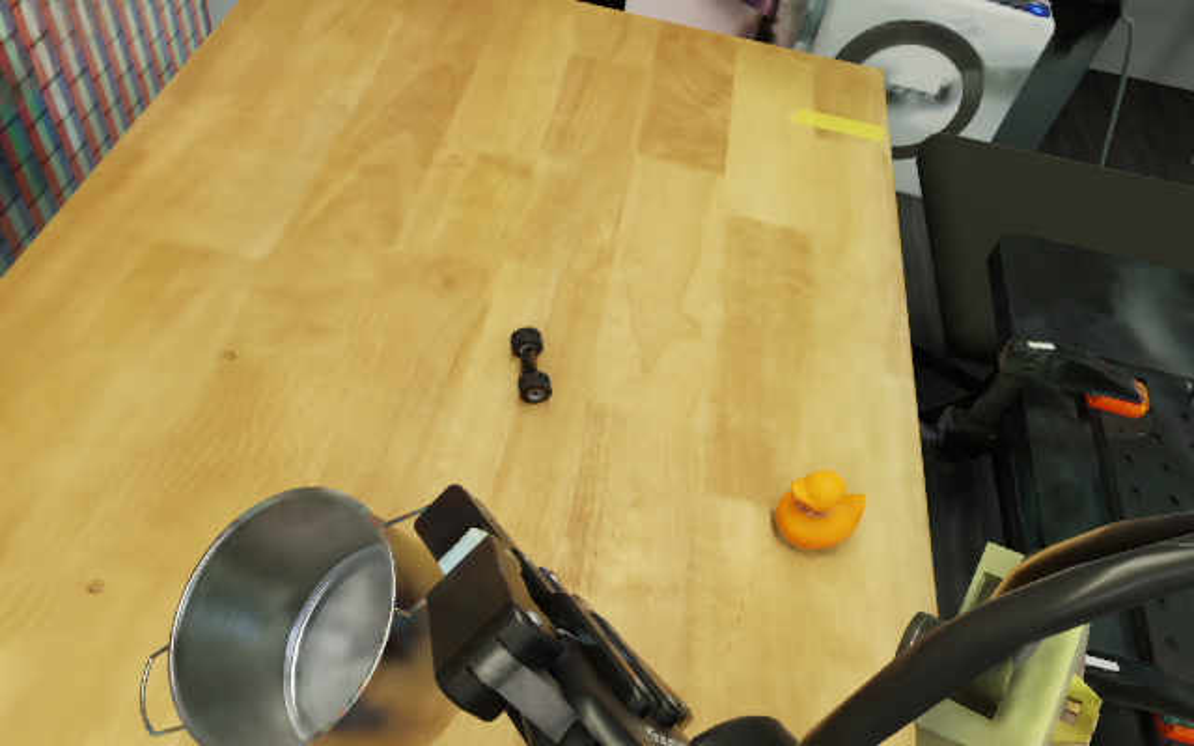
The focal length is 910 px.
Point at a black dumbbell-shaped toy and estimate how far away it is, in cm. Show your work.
Pixel: (538, 390)
Opposite edges: (524, 328), (537, 402)
Apparent span = sqrt((537 - 524)^2 + (402 - 328)^2) = 75 px
Physical span ≈ 5.0 cm
Distance = focal length * physical span / apparent span = 910 * 5.0 / 75 = 60.7 cm
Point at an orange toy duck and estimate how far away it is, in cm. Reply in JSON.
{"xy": [803, 510], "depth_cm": 51.7}
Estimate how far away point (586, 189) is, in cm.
71.9
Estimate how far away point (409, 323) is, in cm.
60.2
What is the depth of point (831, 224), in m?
0.737
